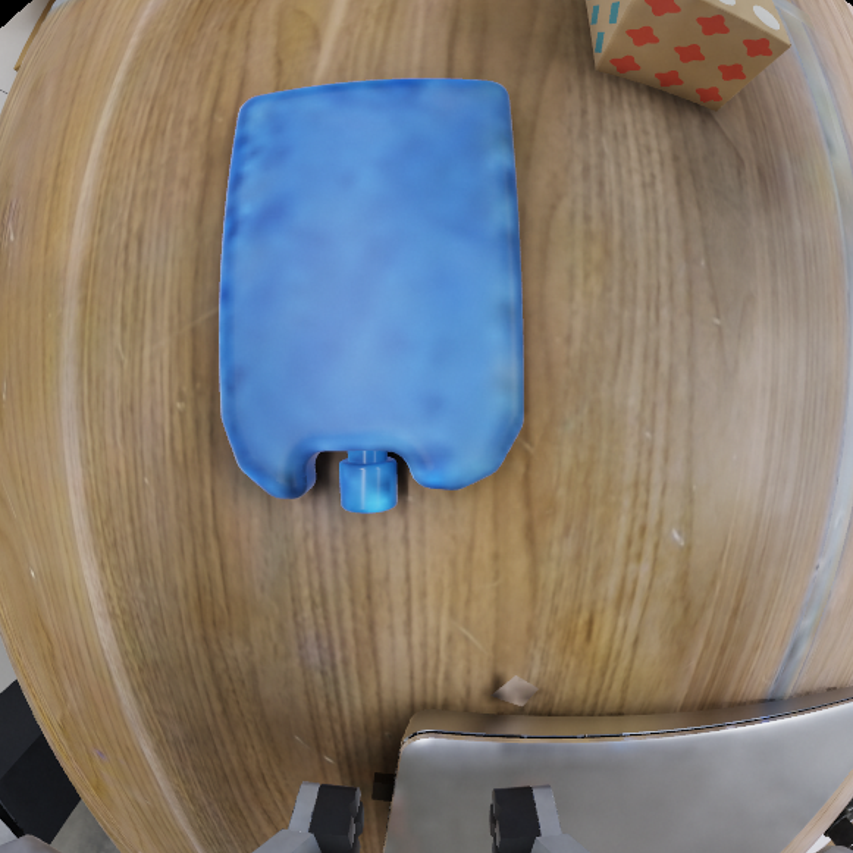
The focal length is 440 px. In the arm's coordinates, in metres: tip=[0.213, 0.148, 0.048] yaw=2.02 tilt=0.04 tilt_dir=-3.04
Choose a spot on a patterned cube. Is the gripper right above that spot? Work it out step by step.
Patterned cube: pixel (637, 35)
Going straight down, the gripper lands at: (427, 658)
Offset right in the image ≈ 0.072 m
Offset up in the image ≈ 0.233 m
Image right, in the arm's axes = (cos(yaw), sin(yaw)) = (cos(2.02), sin(2.02)) = (-0.434, 0.901)
Image up, in the arm's axes = (-sin(yaw), cos(yaw)) = (-0.901, -0.434)
Move = offset right × image right + offset up × image up = 0.072 × (-0.434, 0.901) + 0.233 × (-0.901, -0.434) = (-0.241, -0.036) m
New position = tip + move = (0.213, 0.148) + (-0.241, -0.036) = (-0.028, 0.112) m
Distance to move = √((-0.241)² + (-0.036)²) = 0.244 m
Lined up (within 0.02 m)? 0.244 ≥ 0.02, so no
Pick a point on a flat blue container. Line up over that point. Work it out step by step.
Flat blue container: pixel (383, 256)
Going straight down, the gripper lands at: (427, 658)
Offset right in the image ≈ -0.010 m
Offset up in the image ≈ 0.138 m
Image right, in the arm's axes = (cos(yaw), sin(yaw)) = (cos(2.02), sin(2.02)) = (-0.434, 0.901)
Image up, in the arm's axes = (-sin(yaw), cos(yaw)) = (-0.901, -0.434)
Move = offset right × image right + offset up × image up = -0.010 × (-0.434, 0.901) + 0.138 × (-0.901, -0.434) = (-0.120, -0.069) m
New position = tip + move = (0.213, 0.148) + (-0.120, -0.069) = (0.093, 0.079) m
Distance to move = √((-0.120)² + (-0.069)²) = 0.138 m
Lined up to begin with (within 0.02 m)? 0.138 ≥ 0.02, so no
